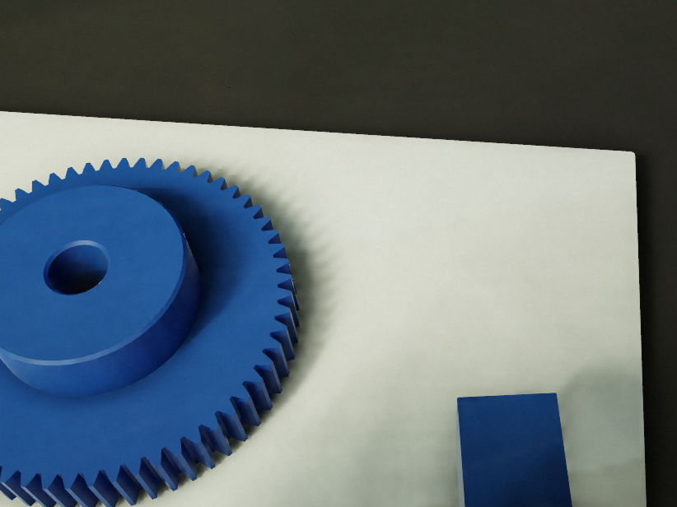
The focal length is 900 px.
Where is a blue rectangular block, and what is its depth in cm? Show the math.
Pixel: (534, 505)
Edges: (459, 504), (570, 496)
Span in pixels = √((570 - 459)² + (504 - 496)²) = 111 px
Physical span ≈ 1.3 cm
Depth = focal length · physical span / span in pixels = 900 · 1.3 / 111 = 10.5 cm
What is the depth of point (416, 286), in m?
0.157
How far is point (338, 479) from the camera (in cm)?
13.8
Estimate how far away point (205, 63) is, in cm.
19.9
